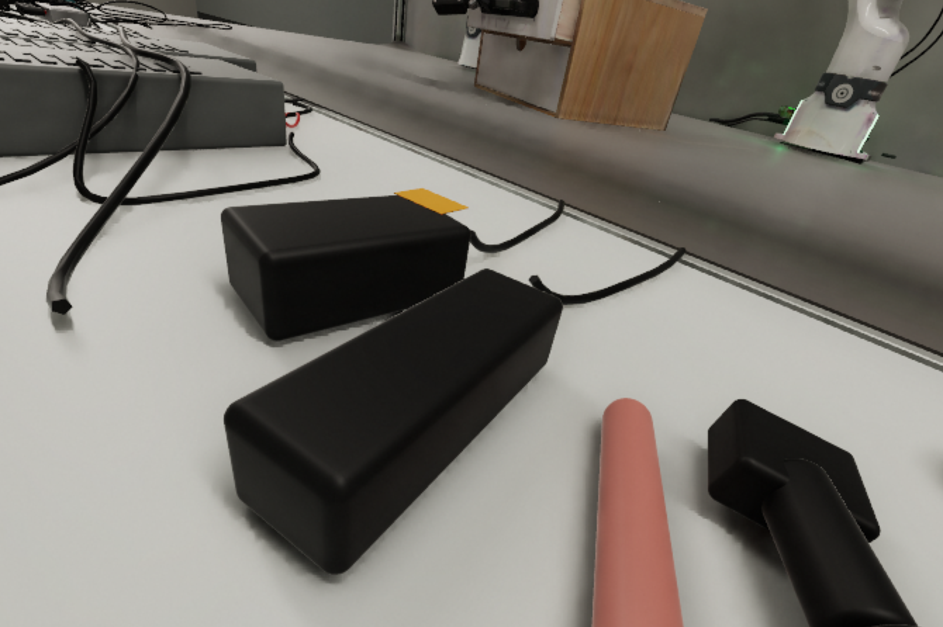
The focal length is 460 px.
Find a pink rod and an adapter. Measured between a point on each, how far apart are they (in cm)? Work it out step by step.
Pink rod: at (632, 513), depth ≈ 10.5 cm
Adapter: at (346, 447), depth ≈ 8.9 cm
Offset across the image ≈ 6.3 cm
Depth offset = 10.5 - 8.9 = 1.6 cm
Distance = √(offset across the image² + depth offset²) = √(6.3² + 1.6²) = 6.5 cm
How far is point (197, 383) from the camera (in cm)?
13.9
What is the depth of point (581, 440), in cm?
14.5
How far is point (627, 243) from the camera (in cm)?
31.4
